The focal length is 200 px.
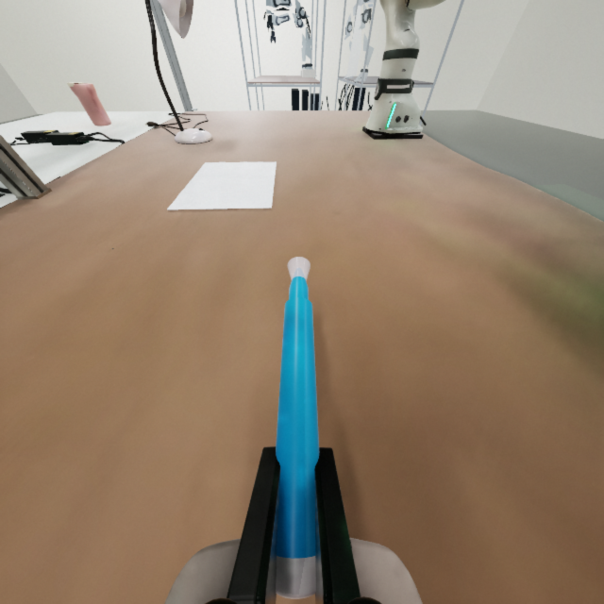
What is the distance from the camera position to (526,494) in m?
0.14

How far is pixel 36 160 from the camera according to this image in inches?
24.36

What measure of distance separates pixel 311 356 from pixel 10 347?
1.099ft

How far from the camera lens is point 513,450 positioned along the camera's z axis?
158 millimetres

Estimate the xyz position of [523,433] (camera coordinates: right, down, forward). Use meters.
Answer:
(0.181, 0.108, 0.165)

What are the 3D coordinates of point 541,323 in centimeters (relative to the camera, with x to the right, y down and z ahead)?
(27.9, 2.5, 23.6)

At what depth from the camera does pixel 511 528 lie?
13.2 cm

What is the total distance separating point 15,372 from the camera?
0.20 metres

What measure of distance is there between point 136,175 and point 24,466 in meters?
0.64

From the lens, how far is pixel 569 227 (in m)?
0.37

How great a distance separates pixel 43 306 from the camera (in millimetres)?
248

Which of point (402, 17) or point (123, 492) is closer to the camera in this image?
point (123, 492)

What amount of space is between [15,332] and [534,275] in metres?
0.66

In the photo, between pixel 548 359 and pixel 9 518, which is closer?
pixel 9 518

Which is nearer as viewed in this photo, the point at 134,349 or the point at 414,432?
the point at 414,432

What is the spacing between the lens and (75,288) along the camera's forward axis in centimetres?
26.8

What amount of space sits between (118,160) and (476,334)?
0.96m
